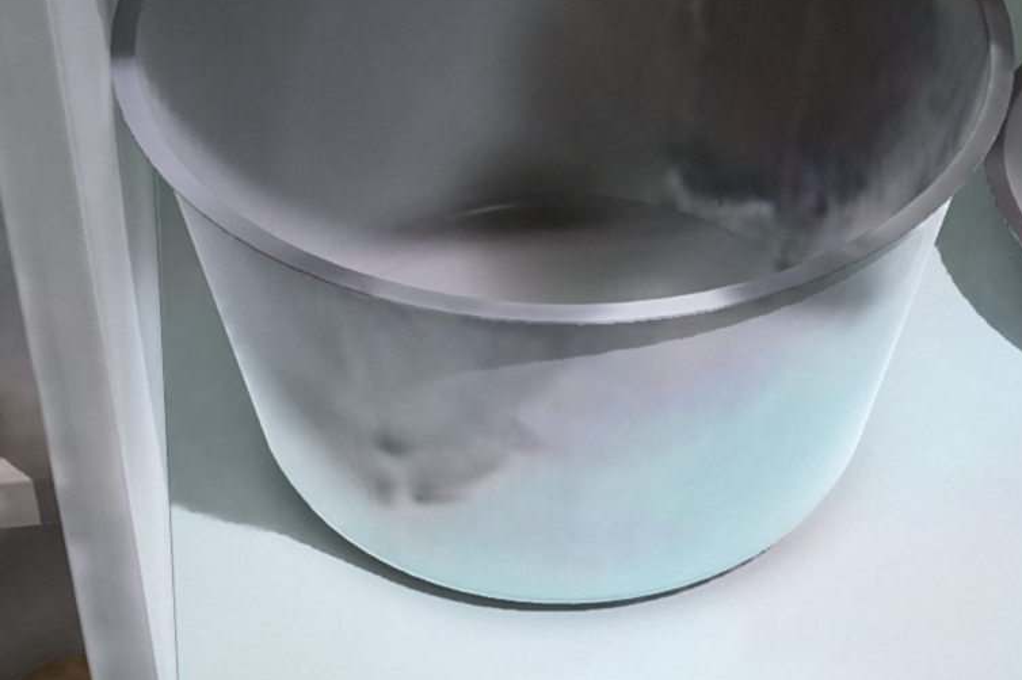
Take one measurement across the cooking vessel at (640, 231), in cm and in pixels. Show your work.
Actual size ≈ 20.5 cm
Edge pixels: (189, 231), (937, 231)
Apparent size = 937 - 189 = 748 px
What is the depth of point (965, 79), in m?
0.770
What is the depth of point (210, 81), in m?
0.798
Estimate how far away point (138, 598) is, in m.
0.649
